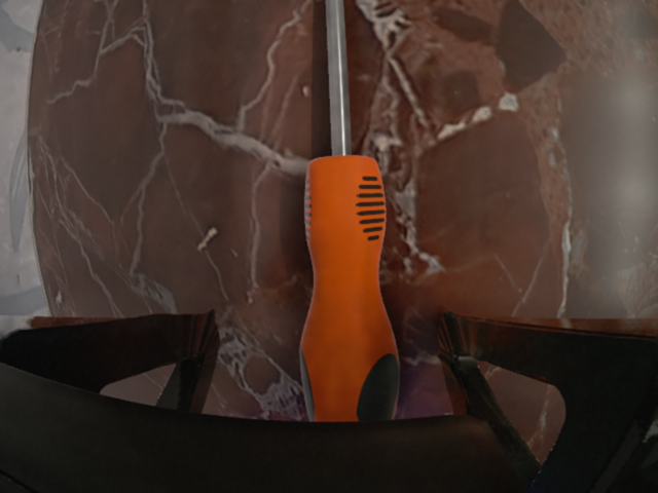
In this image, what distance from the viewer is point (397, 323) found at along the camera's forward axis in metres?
0.105

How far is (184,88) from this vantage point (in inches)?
4.20

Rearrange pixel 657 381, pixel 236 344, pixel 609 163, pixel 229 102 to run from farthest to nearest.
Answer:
pixel 236 344, pixel 229 102, pixel 609 163, pixel 657 381

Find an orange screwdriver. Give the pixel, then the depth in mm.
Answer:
(343, 346), 82 mm

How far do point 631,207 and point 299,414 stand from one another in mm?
147

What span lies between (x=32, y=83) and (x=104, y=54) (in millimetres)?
87

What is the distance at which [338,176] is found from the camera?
0.078 meters

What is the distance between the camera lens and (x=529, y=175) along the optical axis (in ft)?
0.275

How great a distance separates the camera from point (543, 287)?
3.52 inches

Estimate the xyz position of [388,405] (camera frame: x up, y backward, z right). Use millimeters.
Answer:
(-47, -89, 18)

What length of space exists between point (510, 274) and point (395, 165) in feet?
0.162

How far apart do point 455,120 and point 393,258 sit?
4.6cm

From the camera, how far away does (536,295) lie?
0.297 feet

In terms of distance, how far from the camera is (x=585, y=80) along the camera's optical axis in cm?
7.1

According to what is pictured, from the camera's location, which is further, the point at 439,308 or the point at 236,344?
the point at 236,344

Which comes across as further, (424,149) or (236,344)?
(236,344)

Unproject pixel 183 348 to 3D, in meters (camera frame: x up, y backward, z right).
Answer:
(-0.025, -0.073, -0.036)

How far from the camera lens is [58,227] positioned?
14.6 cm
